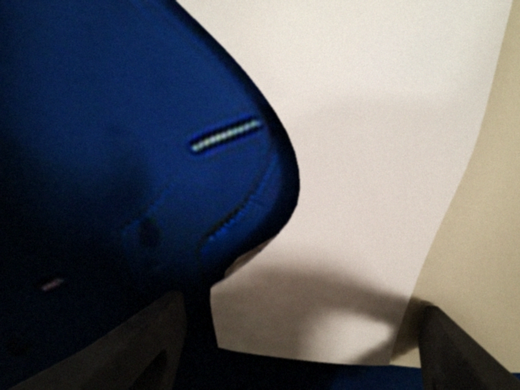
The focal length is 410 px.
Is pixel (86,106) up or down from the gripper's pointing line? up
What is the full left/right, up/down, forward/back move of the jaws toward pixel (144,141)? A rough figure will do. 4 cm left, 5 cm up, 1 cm forward
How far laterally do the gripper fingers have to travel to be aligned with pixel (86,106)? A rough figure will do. 5 cm left
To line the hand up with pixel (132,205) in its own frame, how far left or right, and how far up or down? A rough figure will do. 4 cm left, 3 cm up
